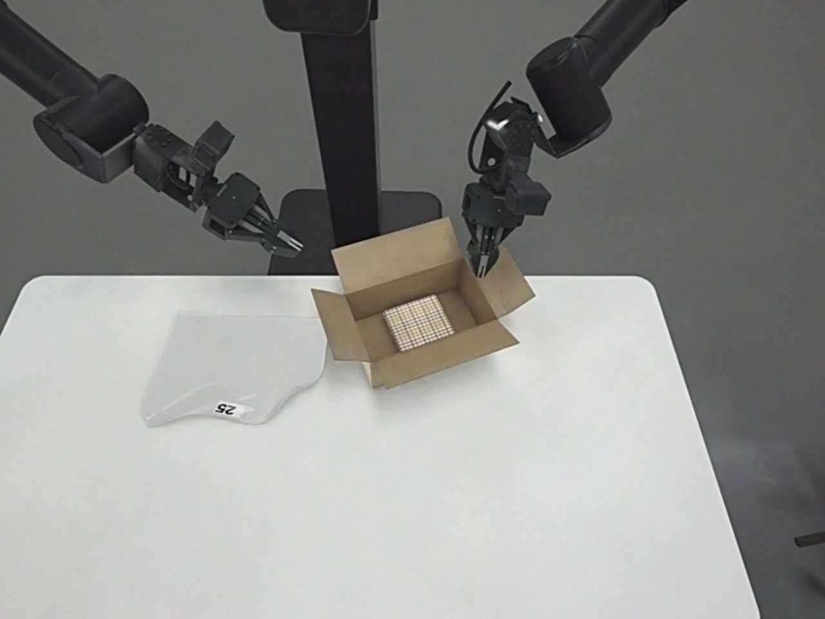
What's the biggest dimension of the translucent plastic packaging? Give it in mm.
278 millimeters.
